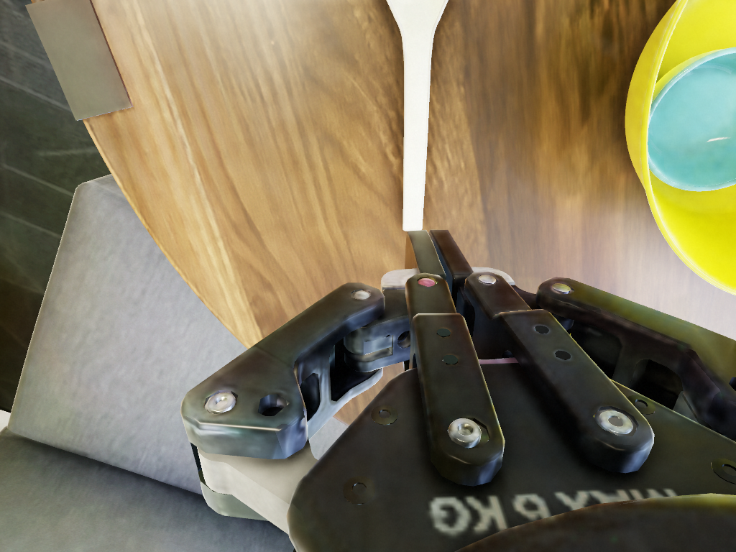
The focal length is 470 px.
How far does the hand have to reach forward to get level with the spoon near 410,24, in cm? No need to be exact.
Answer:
8 cm
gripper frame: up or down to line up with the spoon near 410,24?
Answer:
up
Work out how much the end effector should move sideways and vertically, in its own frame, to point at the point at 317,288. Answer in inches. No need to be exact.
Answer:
2 in left and 2 in down
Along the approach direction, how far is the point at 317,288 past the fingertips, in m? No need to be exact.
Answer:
0.08 m
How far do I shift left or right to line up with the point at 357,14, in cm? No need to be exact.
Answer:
2 cm left
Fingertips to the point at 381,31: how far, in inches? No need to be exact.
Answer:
5 in
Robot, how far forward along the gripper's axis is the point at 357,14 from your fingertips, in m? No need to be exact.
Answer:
0.09 m
